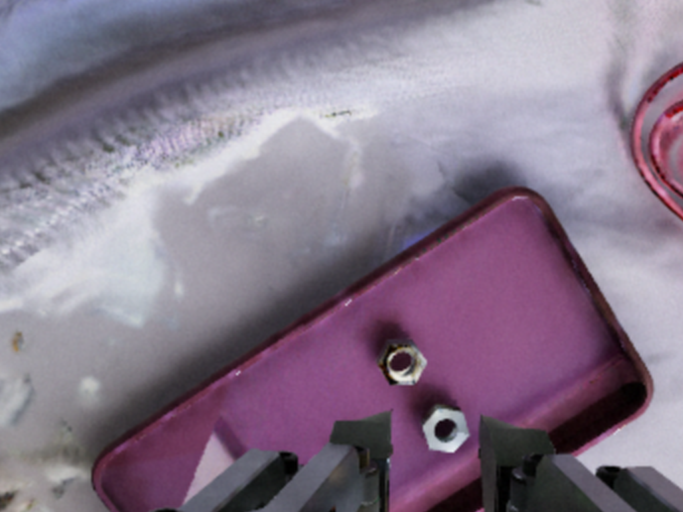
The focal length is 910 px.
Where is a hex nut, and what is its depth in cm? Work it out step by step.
Pixel: (447, 411)
Edge pixels: (436, 402), (453, 452)
Size in pixels = sqrt((453 - 436)^2 + (452 - 402)^2) = 53 px
True size ≈ 1.6 cm
Depth = focal length * true size / size in pixels = 910 * 1.6 / 53 = 27.5 cm
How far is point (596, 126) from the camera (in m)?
0.28
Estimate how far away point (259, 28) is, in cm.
25.4
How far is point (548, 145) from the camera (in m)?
0.28
